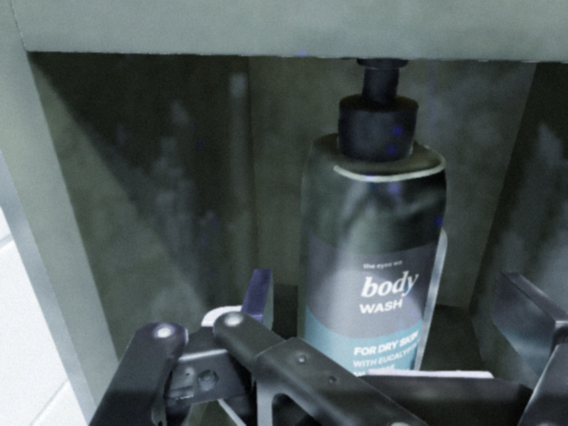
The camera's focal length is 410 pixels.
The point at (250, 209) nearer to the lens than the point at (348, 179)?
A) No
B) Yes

A

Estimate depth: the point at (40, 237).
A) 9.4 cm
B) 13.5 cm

B

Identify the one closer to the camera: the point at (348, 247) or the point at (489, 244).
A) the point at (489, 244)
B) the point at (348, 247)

B

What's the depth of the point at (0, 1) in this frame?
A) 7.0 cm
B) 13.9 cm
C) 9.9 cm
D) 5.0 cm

C

